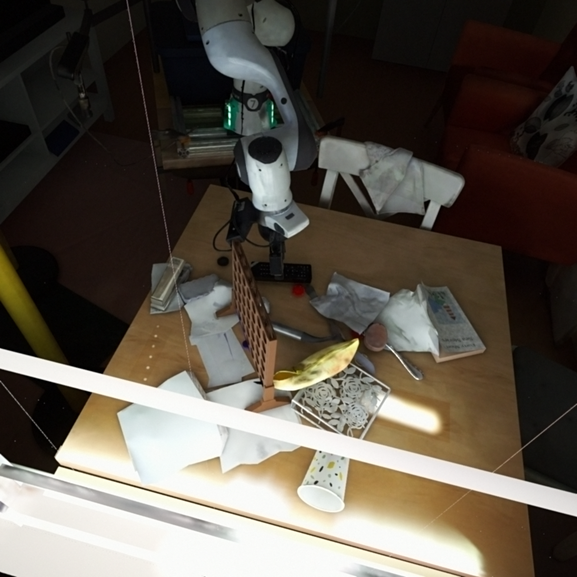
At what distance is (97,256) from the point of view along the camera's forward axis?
219.2cm

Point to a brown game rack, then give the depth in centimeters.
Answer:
[242,278], 91.2 centimeters

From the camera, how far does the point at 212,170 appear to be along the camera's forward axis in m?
1.605

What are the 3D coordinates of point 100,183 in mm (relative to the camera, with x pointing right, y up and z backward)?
(-1036, 578, -2535)

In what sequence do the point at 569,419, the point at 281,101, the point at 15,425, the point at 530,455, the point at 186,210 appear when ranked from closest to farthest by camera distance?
the point at 281,101 → the point at 530,455 → the point at 569,419 → the point at 15,425 → the point at 186,210

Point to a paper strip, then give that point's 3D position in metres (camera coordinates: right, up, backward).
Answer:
(219, 354), at (-0.158, -0.150, -1.048)

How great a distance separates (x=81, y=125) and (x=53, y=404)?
98.9 cm

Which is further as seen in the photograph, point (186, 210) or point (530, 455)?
point (186, 210)

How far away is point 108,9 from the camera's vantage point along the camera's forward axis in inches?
61.81

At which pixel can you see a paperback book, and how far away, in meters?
[456, 325], 1.127 meters

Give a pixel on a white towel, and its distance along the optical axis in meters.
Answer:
(389, 163), 1.336 meters

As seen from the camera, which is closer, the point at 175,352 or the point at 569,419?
the point at 175,352

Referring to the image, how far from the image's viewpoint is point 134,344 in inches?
41.24

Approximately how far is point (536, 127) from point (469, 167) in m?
0.536

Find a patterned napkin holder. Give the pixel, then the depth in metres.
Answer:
[348,379], 0.991 metres

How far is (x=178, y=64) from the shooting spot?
161.6 centimetres

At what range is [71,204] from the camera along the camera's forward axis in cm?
240.8

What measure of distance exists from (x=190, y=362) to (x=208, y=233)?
41.7 cm

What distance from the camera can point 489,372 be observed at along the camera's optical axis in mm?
1077

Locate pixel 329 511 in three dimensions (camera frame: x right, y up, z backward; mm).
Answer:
(75, -410, -844)

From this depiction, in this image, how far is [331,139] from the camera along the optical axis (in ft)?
4.417

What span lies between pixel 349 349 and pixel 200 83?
123.0 cm
